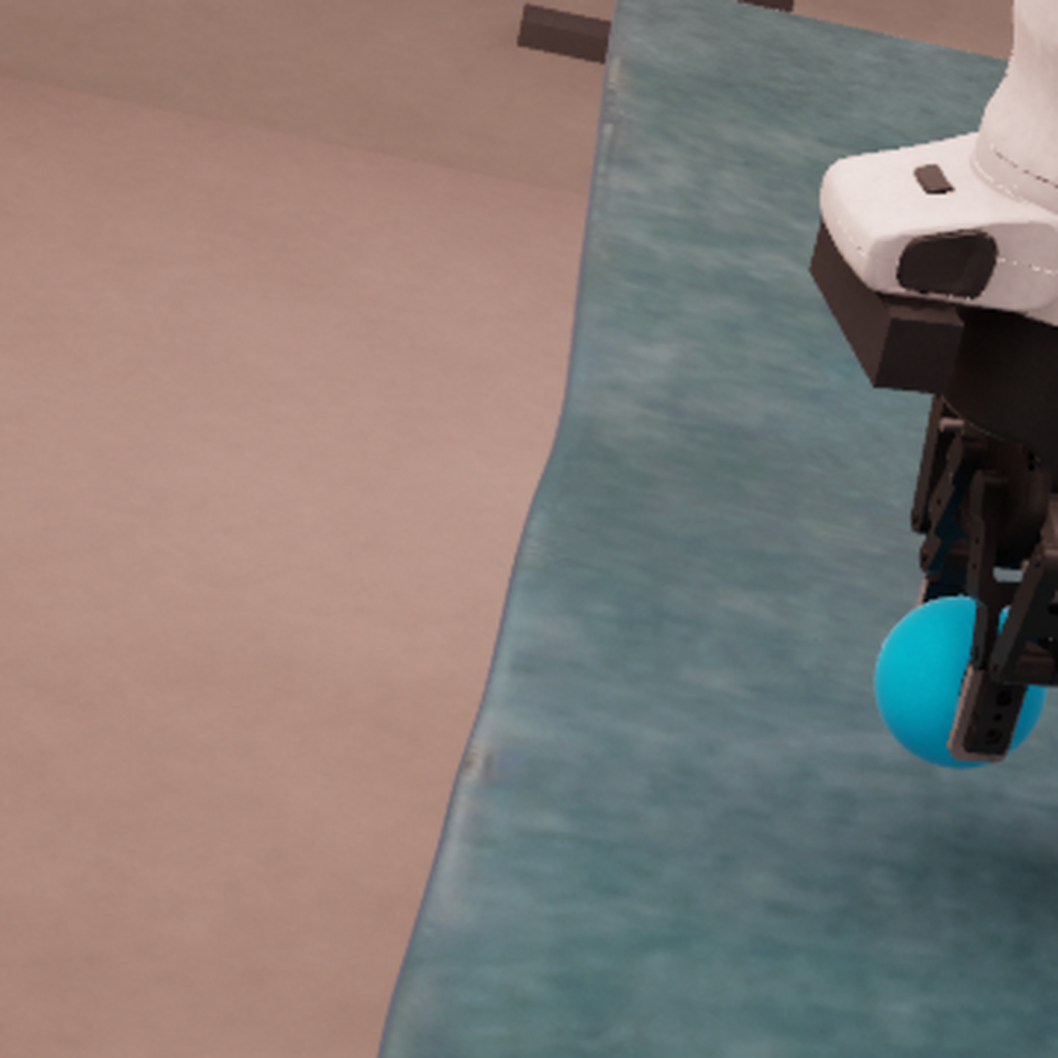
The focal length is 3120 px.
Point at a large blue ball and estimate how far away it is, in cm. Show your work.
Position in the image: (927, 665)
Opposite edges: (921, 605), (935, 763)
Size in the image = sqrt((935 - 921)**2 + (763 - 605)**2) = 159 px
True size ~ 5.7 cm
Depth = focal length * true size / size in the image = 3120 * 5.7 / 159 = 111.8 cm
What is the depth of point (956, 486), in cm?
110.0
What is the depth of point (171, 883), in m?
2.252
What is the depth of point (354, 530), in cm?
277.6
